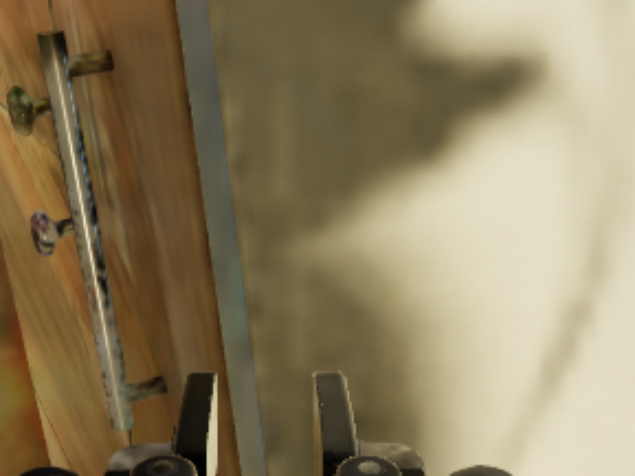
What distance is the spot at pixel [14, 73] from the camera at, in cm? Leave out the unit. 68.1
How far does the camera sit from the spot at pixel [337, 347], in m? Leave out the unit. 0.340
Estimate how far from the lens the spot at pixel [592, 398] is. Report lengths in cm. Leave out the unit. 40.8
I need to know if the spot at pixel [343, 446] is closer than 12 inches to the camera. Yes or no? Yes.
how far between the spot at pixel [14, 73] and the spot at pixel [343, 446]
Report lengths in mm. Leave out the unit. 572
